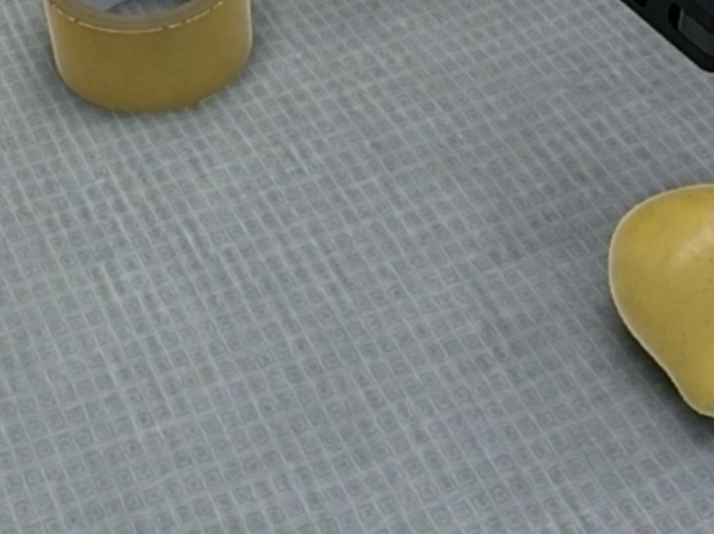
Which is the far one, point column 283, row 65 or point column 51, row 406? Answer in a sentence.
Depth comparison of point column 283, row 65 and point column 51, row 406: the farther is point column 283, row 65.
Checking: how far is the tape roll at column 102, row 51 from my camera right now? A rough figure will do. Answer in a sentence.
The range from the camera to the tape roll at column 102, row 51 is 65 cm.
Depth to point column 200, row 477, please. A rough figure will do. Answer in a sentence.
Along the camera's viewing axis, point column 200, row 477 is 55 cm out.
Quick one: depth of point column 139, row 2? A rough figure will do. Answer in a sentence.
Relative to the camera, point column 139, row 2 sits at a depth of 73 cm.
From the camera, how far is point column 324, row 497? A rough figure will do. Answer in a sentence.
The camera is separated from point column 324, row 497 by 55 cm.
Which is farther out, point column 384, row 95 or point column 164, row 360? Answer in a sentence.
From the camera's viewpoint, the farther of point column 384, row 95 and point column 164, row 360 is point column 384, row 95.
